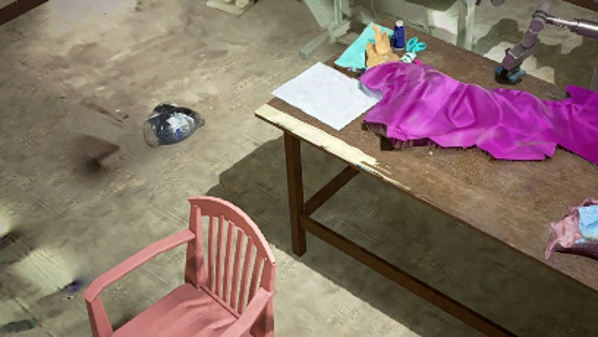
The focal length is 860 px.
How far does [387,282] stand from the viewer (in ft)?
12.134

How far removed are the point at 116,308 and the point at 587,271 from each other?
6.432 ft

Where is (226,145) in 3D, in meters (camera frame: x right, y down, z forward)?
(-0.369, -0.116, 4.418)

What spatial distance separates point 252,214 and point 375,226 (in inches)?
22.68

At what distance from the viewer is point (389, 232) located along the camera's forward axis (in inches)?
154.13

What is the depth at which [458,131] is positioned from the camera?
3.068m

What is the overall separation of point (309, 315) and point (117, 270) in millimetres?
950

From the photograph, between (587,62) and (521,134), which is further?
(587,62)

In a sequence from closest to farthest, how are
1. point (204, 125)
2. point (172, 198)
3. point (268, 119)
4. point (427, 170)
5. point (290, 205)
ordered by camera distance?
point (427, 170), point (268, 119), point (290, 205), point (172, 198), point (204, 125)

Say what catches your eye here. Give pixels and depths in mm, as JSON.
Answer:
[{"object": "magenta fabric", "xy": [579, 128], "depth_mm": 3118}, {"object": "white sheet", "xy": [311, 93], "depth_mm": 3378}]

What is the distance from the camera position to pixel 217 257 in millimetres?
3023

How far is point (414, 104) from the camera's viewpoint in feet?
10.199

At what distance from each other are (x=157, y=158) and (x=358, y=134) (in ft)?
4.934

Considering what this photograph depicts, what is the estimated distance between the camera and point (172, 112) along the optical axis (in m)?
4.430

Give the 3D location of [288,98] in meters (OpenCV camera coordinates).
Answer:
(-0.043, -0.270, 3.356)

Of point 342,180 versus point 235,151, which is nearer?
point 342,180

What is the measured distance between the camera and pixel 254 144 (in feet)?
14.489

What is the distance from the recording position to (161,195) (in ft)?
13.665
